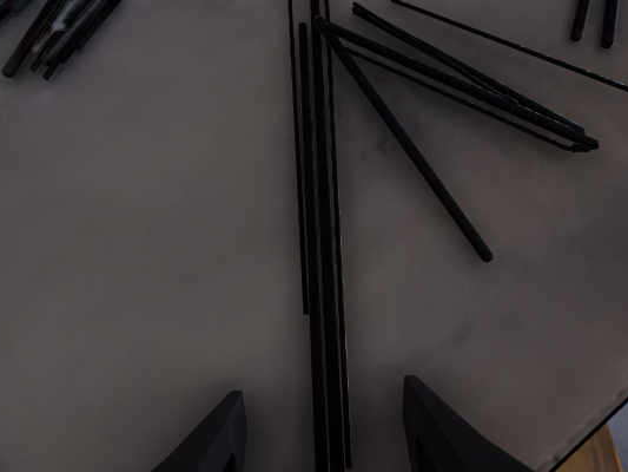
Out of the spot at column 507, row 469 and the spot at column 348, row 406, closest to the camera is the spot at column 507, row 469.
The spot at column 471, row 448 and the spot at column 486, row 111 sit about 0.101 m from each other.
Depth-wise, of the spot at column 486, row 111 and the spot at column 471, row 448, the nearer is the spot at column 471, row 448.
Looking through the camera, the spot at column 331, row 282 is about 0.122 m away.
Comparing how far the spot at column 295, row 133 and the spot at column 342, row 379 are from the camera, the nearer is the spot at column 342, row 379.
